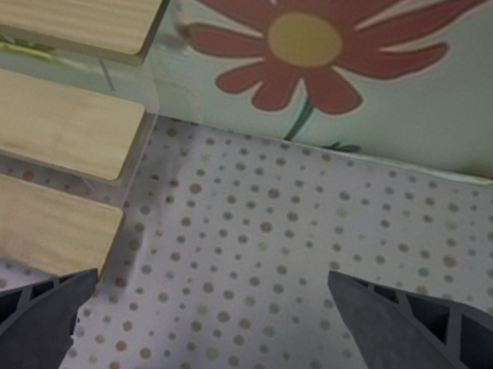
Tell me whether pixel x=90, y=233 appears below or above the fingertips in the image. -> Above.
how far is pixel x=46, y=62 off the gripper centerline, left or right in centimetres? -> Left by 14.6 cm.
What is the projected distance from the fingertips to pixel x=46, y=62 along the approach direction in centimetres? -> 24.6 cm.
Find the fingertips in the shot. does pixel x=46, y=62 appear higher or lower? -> Higher.
